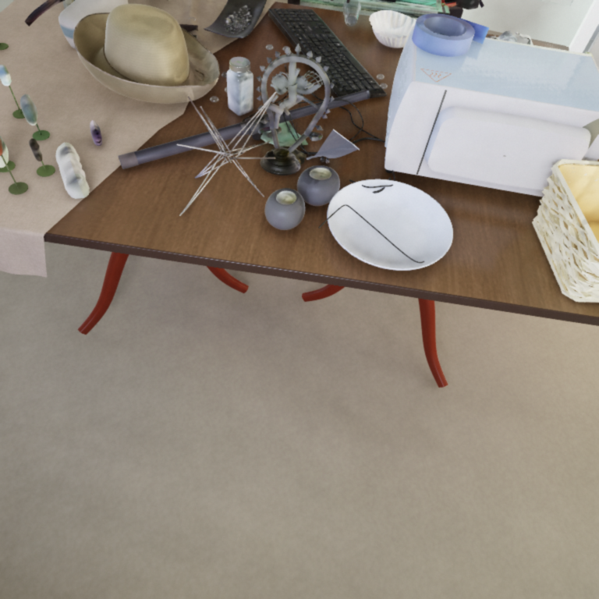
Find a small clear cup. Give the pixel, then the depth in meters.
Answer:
(352,13), 1.291 meters

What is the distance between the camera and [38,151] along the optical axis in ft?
2.686

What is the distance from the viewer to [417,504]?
1307mm

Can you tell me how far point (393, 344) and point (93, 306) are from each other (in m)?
1.041

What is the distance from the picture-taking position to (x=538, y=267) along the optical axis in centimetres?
82.7

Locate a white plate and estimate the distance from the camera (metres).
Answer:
(359, 217), 0.855 metres

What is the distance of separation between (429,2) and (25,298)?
5.427 feet

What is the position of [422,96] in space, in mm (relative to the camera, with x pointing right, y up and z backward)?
(209, 346, -793)

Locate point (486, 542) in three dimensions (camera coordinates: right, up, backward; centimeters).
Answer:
(50.6, -65.8, -126.3)

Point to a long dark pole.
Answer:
(142,157)

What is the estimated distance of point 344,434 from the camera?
1408 mm

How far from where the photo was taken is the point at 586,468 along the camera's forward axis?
4.613ft

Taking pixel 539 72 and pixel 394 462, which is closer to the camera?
pixel 539 72

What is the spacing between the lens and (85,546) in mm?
1183

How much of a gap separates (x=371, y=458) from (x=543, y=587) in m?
0.530

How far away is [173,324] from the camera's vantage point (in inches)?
62.39

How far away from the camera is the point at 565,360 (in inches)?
64.01

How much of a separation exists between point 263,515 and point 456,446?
0.611 m

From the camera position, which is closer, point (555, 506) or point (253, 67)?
point (253, 67)

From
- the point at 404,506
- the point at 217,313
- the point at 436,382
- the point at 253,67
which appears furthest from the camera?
the point at 217,313

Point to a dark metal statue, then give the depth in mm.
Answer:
(280, 167), 907 mm

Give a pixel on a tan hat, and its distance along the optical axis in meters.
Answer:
(124, 52), 0.950 meters
